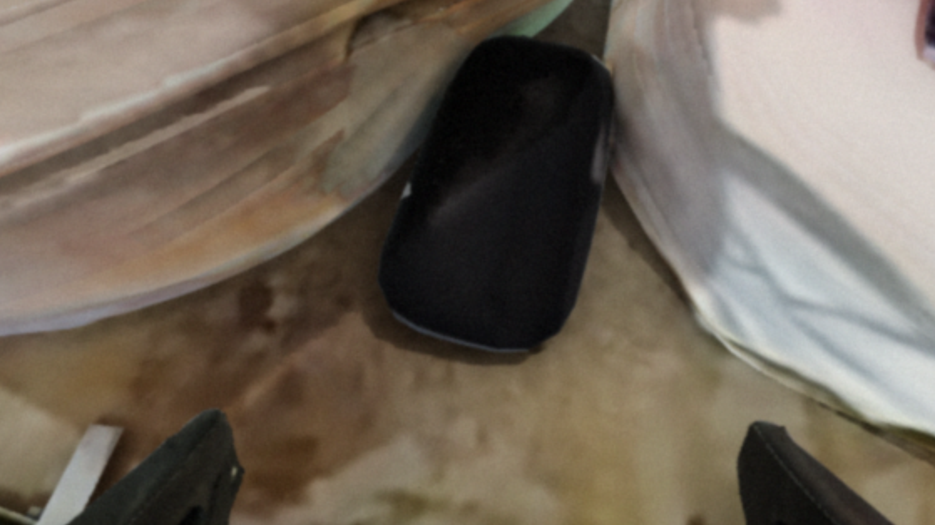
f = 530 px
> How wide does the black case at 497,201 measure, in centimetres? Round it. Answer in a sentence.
In reality, the black case at 497,201 is 6 centimetres wide.
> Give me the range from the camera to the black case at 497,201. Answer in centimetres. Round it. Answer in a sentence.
The depth of the black case at 497,201 is 16 centimetres.
